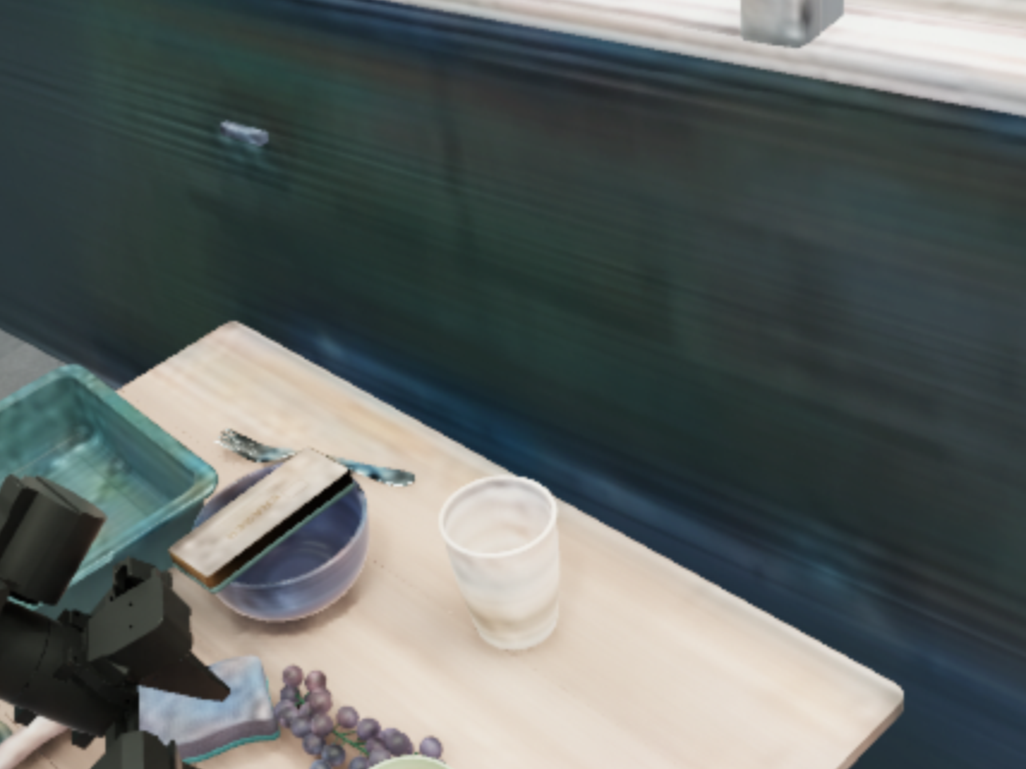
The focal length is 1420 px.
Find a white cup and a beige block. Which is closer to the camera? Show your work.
White cup: pixel (518, 564), depth ~ 99.0 cm
Beige block: pixel (228, 530), depth ~ 108.9 cm
Depths: 99.0 < 108.9
Answer: white cup
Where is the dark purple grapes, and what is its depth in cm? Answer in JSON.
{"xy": [387, 741], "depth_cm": 96.5}
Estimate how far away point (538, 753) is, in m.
0.979
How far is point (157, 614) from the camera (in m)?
0.853
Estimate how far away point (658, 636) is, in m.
1.041
